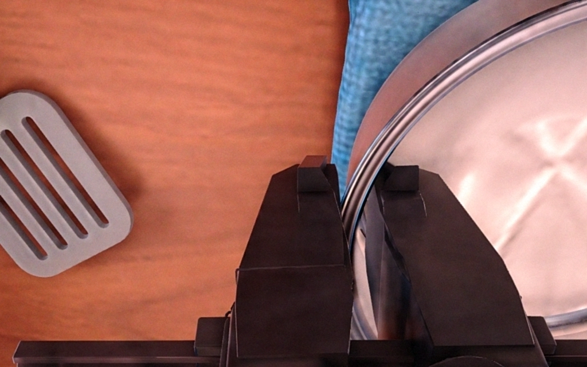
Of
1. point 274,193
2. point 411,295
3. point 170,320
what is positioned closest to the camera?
point 411,295

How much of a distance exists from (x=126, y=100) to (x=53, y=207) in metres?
0.030

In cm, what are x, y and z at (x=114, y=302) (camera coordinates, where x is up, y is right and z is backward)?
(-3.1, -4.7, -18.4)

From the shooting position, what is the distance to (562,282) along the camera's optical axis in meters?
0.162

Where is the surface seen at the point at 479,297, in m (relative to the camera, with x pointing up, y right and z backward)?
(-0.015, 0.025, -0.095)

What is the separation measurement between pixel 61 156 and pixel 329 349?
0.292 ft

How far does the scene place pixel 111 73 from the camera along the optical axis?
149 millimetres

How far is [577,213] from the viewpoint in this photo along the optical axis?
15.2 centimetres

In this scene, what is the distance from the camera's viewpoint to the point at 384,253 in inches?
4.30

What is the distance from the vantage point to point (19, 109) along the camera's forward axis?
0.149 meters

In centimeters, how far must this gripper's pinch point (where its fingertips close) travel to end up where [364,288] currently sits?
1.7

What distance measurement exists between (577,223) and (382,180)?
57 millimetres

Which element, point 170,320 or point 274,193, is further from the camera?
point 170,320

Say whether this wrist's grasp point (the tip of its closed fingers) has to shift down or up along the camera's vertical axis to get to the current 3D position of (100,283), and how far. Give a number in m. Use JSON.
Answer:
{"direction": "down", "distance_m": 0.020}

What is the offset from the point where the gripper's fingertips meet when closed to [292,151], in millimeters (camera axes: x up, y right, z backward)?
(13, -11, -24)

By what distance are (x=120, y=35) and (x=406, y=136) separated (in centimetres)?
6.2

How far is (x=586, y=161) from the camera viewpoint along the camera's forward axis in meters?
0.145

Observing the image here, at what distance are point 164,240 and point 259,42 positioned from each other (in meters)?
0.057

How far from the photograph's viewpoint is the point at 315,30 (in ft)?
0.471

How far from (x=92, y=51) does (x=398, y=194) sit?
2.85 inches

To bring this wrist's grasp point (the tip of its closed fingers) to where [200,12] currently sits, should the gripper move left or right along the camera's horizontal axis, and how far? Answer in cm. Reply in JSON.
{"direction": "left", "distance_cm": 3.0}

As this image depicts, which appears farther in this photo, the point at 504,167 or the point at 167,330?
the point at 167,330

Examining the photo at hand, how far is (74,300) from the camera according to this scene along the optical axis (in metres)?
0.184

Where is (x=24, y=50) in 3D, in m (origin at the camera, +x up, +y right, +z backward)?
(0.028, -0.056, -0.146)

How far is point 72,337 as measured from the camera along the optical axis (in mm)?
191

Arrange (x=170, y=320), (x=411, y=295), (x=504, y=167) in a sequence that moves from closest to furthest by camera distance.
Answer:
(x=411, y=295)
(x=504, y=167)
(x=170, y=320)
